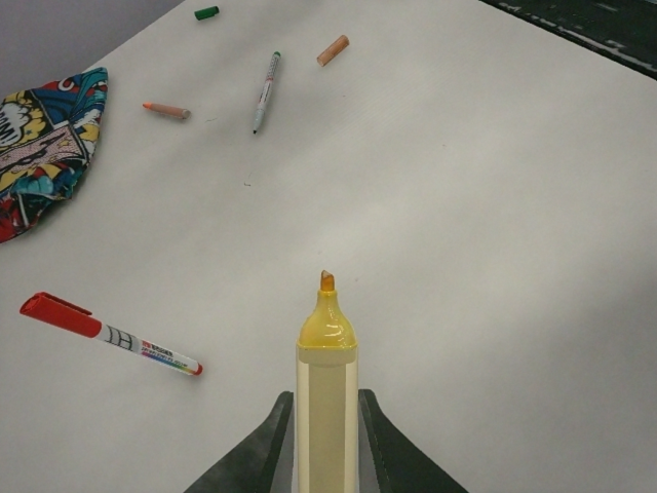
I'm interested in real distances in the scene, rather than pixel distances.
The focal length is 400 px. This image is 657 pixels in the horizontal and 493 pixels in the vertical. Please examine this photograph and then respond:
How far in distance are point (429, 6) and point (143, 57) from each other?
46.6 cm

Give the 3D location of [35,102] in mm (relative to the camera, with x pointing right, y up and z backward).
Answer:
(-459, 226, -625)

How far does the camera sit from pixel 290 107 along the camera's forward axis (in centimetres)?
44.5

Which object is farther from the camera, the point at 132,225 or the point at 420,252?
the point at 132,225

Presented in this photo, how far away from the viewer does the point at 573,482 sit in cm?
20.4

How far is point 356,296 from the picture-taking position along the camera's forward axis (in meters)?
0.30

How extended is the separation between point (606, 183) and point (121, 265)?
43.3 cm

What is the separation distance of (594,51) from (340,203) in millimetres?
250

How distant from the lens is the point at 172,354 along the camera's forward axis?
286 millimetres

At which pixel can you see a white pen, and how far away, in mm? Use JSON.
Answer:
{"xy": [171, 356], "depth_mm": 284}

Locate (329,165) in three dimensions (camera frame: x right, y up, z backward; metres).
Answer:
(0.000, 0.076, -0.378)

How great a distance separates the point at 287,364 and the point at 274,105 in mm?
299

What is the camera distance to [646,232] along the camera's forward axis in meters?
0.25

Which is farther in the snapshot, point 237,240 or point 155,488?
point 237,240

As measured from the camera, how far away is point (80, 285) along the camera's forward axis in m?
0.42

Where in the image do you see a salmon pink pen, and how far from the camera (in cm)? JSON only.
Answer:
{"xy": [166, 110], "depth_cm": 51.7}

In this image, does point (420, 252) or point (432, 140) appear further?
point (432, 140)

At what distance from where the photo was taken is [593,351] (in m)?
0.23

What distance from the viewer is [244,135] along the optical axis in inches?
17.68

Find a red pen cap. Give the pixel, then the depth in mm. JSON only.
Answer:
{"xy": [69, 320], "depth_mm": 216}

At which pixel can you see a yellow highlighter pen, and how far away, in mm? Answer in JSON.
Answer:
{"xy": [315, 343], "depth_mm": 145}
